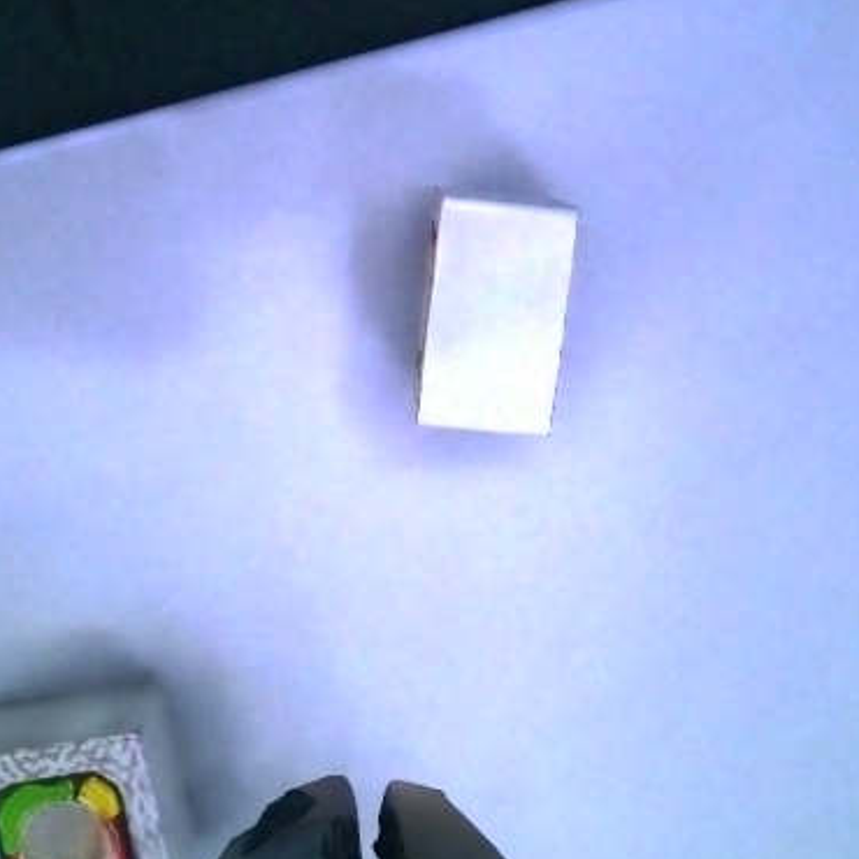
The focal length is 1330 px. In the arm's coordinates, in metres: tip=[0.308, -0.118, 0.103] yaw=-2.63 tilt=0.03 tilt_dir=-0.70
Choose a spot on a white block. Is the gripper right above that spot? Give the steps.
White block: at (504, 374)
Where the gripper would land: (381, 563)
Error right in the image ≈ 0.019 m
Error up in the image ≈ 0.044 m
Image right, in the arm's axes = (cos(yaw), sin(yaw)) = (cos(-2.63), sin(-2.63)) = (-0.872, -0.490)
Image up, in the arm's axes = (-sin(yaw), cos(yaw)) = (0.490, -0.872)
Move = error right × image right + error up × image up = 0.019 × (-0.872, -0.490) + 0.044 × (0.490, -0.872) = (0.005, -0.048) m
Target = tip + move = (0.308, -0.118) + (0.005, -0.048) = (0.313, -0.166) m
Length of the move = √(0.005² + (-0.048)²) = 0.048 m
Lined up (within 0.02 m)? 0.048 ≥ 0.02, so no
